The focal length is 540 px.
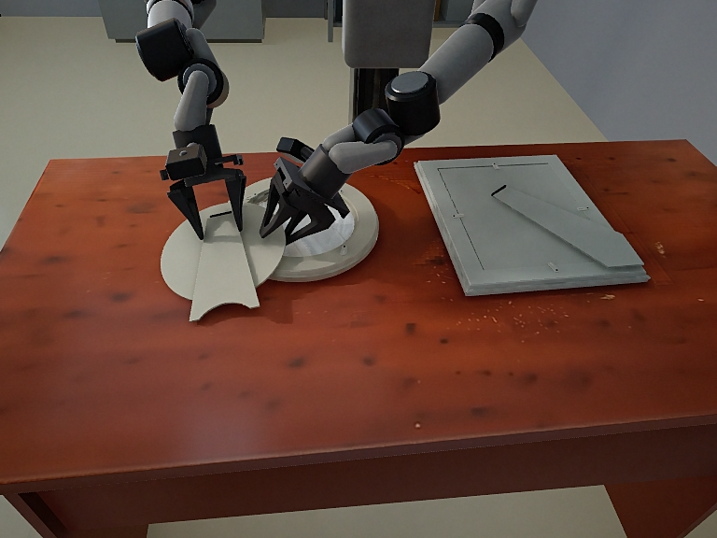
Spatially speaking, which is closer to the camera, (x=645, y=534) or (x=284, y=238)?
(x=284, y=238)

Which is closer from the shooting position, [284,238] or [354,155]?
[354,155]

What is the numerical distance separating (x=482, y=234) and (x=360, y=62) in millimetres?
473

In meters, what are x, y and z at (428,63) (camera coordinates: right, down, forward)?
(0.089, -0.263, 0.685)

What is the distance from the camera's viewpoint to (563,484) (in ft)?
2.899

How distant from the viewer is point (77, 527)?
2.659 feet

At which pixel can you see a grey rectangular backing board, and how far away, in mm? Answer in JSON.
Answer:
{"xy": [516, 207], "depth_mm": 833}

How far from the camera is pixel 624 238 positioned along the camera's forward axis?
2.572 ft

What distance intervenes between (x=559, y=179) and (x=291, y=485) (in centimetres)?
65.0

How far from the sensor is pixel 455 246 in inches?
30.20

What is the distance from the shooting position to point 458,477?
82.7 cm

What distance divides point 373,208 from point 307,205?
6.45 inches

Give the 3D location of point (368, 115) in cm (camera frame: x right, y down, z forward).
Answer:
(1.2, -19.4, 67.8)

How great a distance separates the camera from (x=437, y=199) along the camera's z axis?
84.8 centimetres

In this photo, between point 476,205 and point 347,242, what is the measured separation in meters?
0.225

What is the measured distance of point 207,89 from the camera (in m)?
0.681

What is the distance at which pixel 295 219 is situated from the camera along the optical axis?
2.454ft

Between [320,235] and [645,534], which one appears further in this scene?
[645,534]
